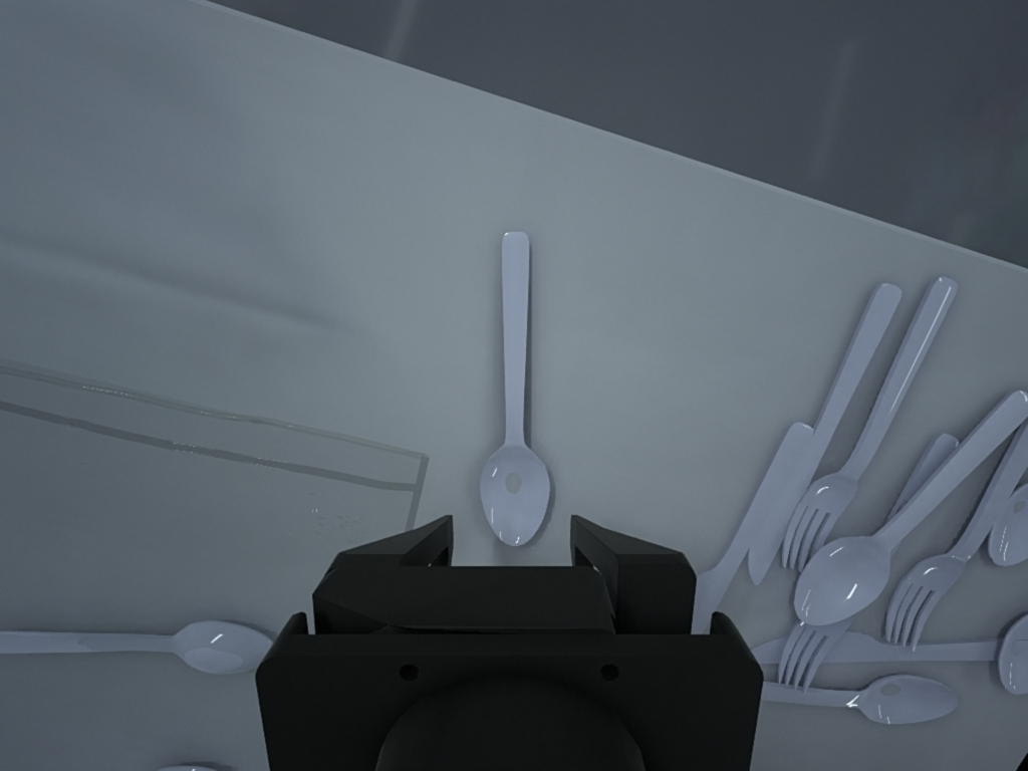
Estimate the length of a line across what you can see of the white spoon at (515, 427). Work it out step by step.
True span ~ 15.1 cm
Edge pixels: (515, 232), (515, 545)
Span in the image = 545 - 232 = 313 px
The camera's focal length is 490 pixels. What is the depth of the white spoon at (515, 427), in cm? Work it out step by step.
Distance = focal length * true span / span in the image = 490 * 15.1 / 313 = 23.6 cm
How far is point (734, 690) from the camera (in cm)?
9.9
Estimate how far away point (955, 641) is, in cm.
26.6
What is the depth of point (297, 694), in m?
0.099
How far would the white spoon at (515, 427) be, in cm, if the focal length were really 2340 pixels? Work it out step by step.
Distance = focal length * true span / span in the image = 2340 * 15.1 / 313 = 112.9 cm
